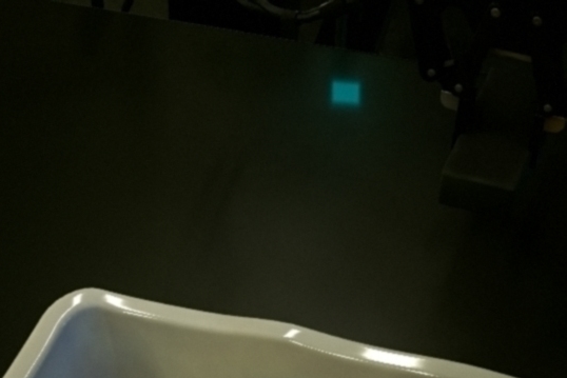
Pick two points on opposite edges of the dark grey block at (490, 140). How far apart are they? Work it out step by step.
Real size ≈ 4.5 cm
Edge pixels: (466, 131), (530, 157)
Size in the image = √((530 - 466)² + (157 - 131)²) = 69 px
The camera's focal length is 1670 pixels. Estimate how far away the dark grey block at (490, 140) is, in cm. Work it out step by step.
Depth = focal length · real size / size in the image = 1670 · 4.5 / 69 = 108.9 cm
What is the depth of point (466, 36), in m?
2.53
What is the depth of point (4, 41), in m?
1.26
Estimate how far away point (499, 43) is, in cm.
101.8
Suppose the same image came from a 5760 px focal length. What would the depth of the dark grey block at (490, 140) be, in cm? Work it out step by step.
Depth = focal length · real size / size in the image = 5760 · 4.5 / 69 = 375.7 cm
